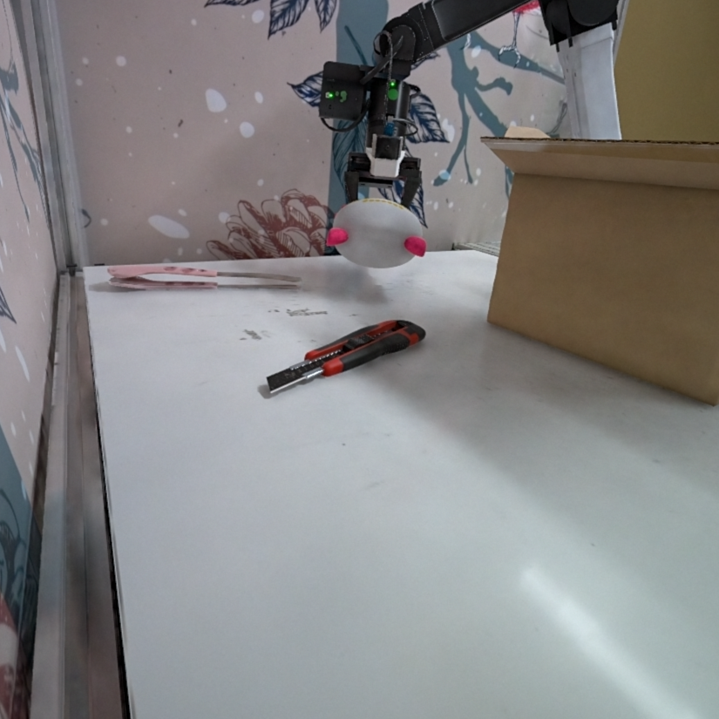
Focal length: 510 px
need distance the brown cardboard box @ (693, 248) to the spot at (218, 328)
Report lengths in cm. Digits only.

41.6

Distance of the brown cardboard box @ (693, 248) from the lens in cm? Digits only.

40.2

Which is the closer of the two, the spot at (114, 236) or the spot at (218, 328)?

spot at (218, 328)

The spot at (400, 299) is how far from the camera in cm? Digits only.

64.5

